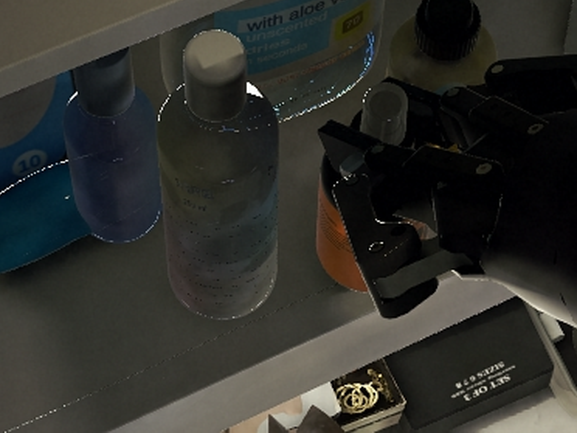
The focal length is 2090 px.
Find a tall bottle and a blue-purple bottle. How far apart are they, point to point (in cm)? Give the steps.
Tall bottle: at (208, 227), depth ≈ 82.0 cm
Blue-purple bottle: at (93, 155), depth ≈ 84.4 cm
Gap in the image plane ≈ 5.6 cm
Depth gap = 84.4 − 82.0 = 2.4 cm
Distance = √(gap in the image plane² + depth gap²) = √(5.6² + 2.4²) = 6.1 cm
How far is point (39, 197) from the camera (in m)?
0.898
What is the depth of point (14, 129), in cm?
88.7
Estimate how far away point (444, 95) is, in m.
0.789
